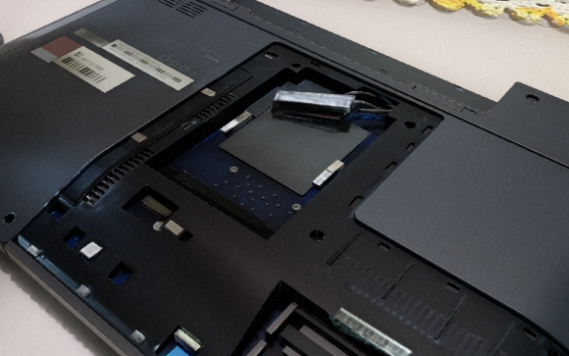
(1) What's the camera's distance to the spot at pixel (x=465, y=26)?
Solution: Around 42.3 centimeters
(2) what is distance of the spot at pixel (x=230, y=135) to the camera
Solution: Around 30.2 centimeters
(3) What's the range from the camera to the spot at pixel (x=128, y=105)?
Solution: Around 29.8 centimeters
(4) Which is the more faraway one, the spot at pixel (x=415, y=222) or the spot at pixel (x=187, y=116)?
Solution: The spot at pixel (x=187, y=116)
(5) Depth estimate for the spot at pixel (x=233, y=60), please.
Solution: Around 32.8 centimeters
